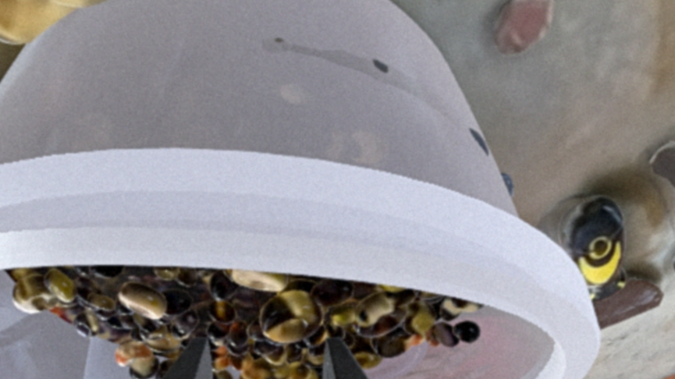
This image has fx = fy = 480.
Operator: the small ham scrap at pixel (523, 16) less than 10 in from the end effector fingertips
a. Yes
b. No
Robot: a.
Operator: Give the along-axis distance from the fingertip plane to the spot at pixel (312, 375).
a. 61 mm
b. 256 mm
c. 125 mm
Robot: a.
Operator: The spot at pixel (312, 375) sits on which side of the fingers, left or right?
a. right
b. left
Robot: a.
